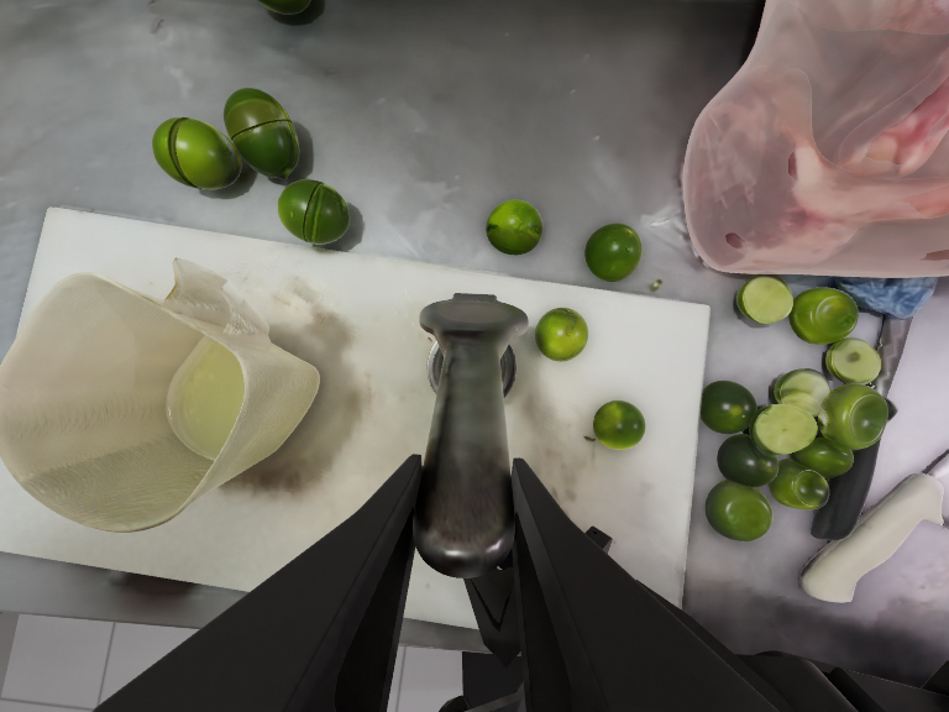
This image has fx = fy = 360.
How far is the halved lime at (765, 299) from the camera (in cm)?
28.3
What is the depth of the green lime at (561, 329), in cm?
29.3
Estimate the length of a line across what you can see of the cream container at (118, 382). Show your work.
Actual size: about 15.5 cm
Opposite edges: (34, 498), (239, 293)
Apparent size = sqrt((239 - 34)^2 + (498 - 293)^2) = 290 px
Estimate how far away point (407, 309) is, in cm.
30.8
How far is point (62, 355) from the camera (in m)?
0.208
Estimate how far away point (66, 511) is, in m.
0.191
